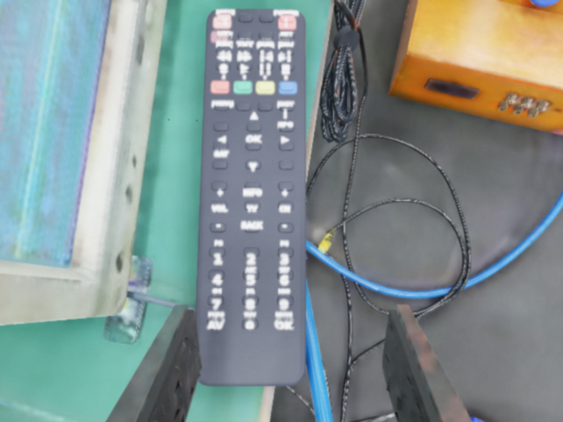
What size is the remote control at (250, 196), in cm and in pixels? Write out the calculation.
True size ≈ 17.3 cm
Opposite edges: (250, 8), (250, 386)
Size in pixels = 386 − 8 = 378 px
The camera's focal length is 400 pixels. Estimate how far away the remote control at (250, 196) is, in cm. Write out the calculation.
Depth = focal length × true size ÷ size in pixels = 400 × 17.3 ÷ 378 = 18.3 cm
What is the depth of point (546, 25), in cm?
34.6
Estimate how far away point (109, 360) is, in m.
0.18
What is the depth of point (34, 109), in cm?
11.7
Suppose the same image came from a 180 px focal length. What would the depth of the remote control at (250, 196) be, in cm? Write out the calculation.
Depth = focal length × true size ÷ size in pixels = 180 × 17.3 ÷ 378 = 8.2 cm
